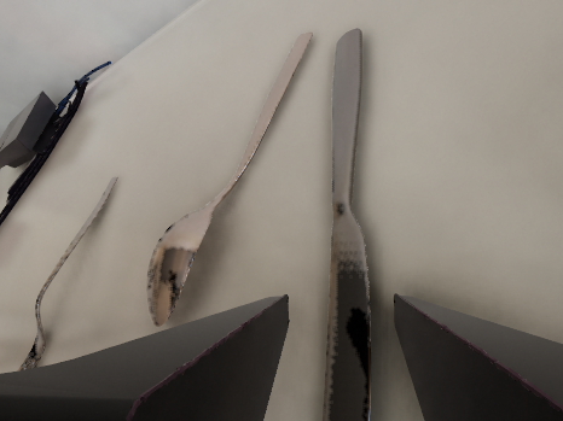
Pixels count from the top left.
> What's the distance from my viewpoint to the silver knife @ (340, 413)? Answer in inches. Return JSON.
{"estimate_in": 4.2}
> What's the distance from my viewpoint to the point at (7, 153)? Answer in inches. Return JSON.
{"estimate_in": 27.1}
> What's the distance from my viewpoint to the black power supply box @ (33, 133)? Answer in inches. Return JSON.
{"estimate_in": 24.8}
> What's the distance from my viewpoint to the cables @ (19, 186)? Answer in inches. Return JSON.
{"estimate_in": 24.4}
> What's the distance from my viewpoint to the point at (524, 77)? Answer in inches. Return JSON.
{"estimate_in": 4.1}
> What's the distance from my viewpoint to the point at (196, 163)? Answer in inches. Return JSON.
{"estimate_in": 9.6}
